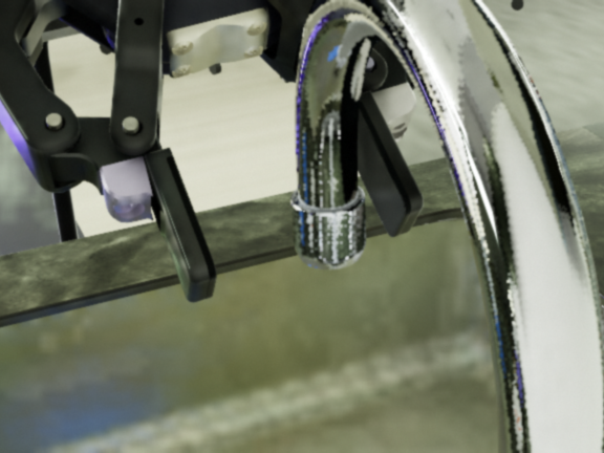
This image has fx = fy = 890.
From the lens, the faucet spout @ (538,208) is about 13.3 cm away.
The spot at pixel (290,268) is at a depth of 67.0 cm.
Out of the spot at pixel (350,85) and the spot at pixel (484,383), closest to the camera is the spot at pixel (350,85).
The distance between the lens and the spot at pixel (9,80) is 23.4 cm.
The depth of the spot at pixel (300,155) is 25.3 cm.
Between the spot at pixel (484,344) and the spot at pixel (575,390), the greater distance from the camera belongs to the spot at pixel (484,344).
Going straight from the spot at pixel (9,80) to the faucet spout @ (538,208) covers 15.5 cm.
